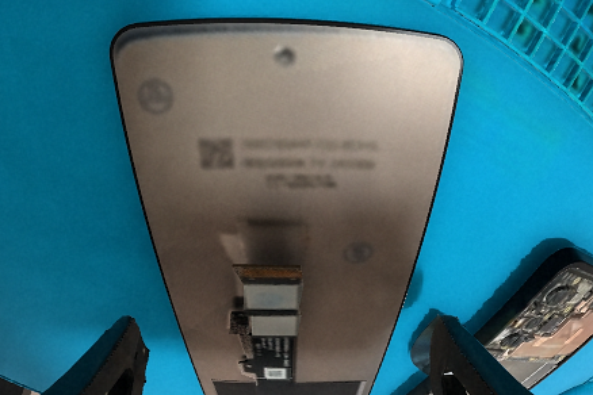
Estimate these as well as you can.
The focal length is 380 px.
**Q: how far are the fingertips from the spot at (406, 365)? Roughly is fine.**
~3 in.

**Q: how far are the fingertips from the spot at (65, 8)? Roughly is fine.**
~4 in.

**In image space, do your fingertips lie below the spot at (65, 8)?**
Yes.

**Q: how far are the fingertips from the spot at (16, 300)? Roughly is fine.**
~4 in.

